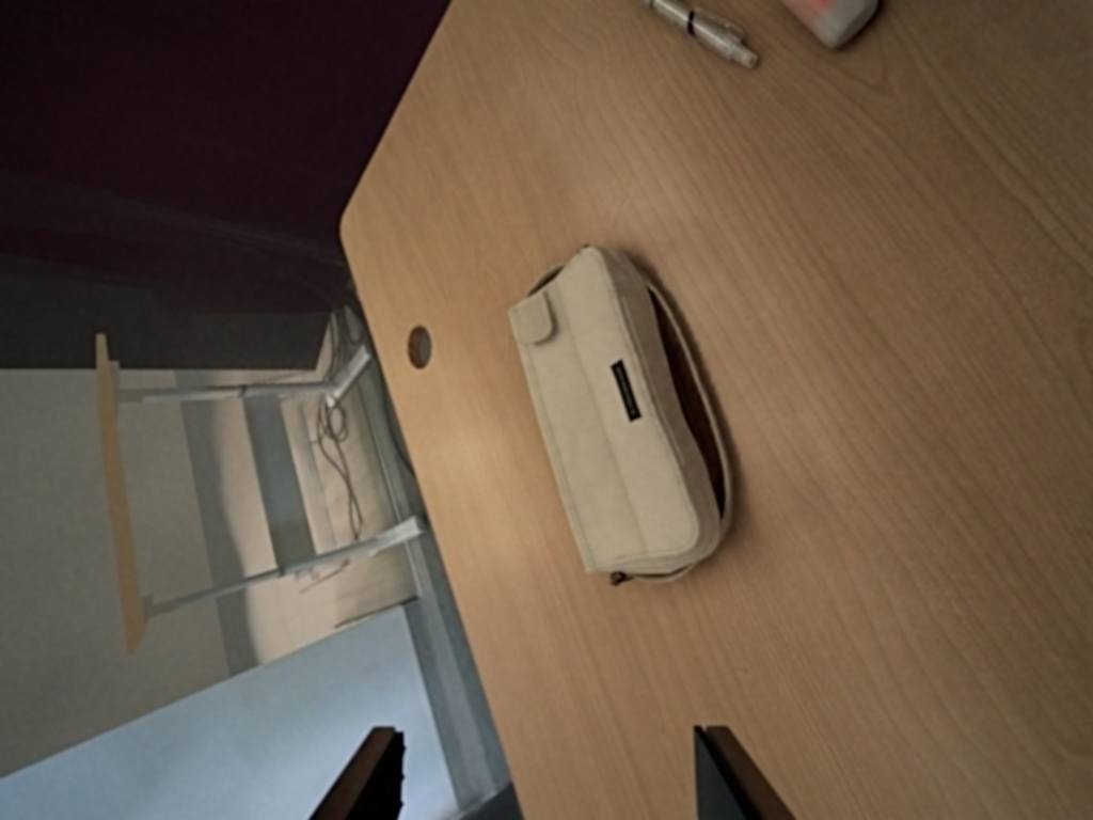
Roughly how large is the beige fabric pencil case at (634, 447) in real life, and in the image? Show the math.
Physical span ≈ 22.0 cm
Edge pixels: (574, 257), (676, 577)
Span in pixels = √((676 − 574)² + (577 − 257)²) = 336 px
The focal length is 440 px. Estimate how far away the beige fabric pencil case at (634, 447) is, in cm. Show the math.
Distance = focal length × physical span / span in pixels = 440 × 22.0 / 336 = 28.8 cm
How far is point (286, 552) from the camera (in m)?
1.63
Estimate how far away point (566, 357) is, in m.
0.31
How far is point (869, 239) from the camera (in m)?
0.22
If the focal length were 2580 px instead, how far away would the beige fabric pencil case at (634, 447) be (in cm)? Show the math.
Distance = focal length × physical span / span in pixels = 2580 × 22.0 / 336 = 168.9 cm
